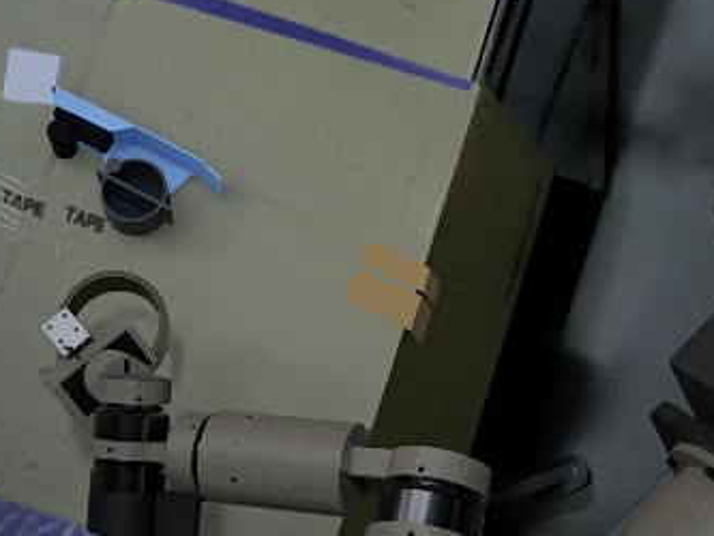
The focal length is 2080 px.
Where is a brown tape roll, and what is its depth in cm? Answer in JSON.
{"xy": [84, 294], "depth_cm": 192.9}
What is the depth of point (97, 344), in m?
1.738
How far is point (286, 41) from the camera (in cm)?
215.8
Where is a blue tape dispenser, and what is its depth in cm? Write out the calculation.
Position in the image: (129, 183)
Edges: (103, 209), (143, 128)
Apparent size = √((143 − 103)² + (209 − 128)²) = 90 px
Actual size ≈ 9.0 cm
Distance = focal length × actual size ÷ apparent size = 2080 × 9.0 ÷ 90 = 208.0 cm
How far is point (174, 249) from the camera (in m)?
2.062
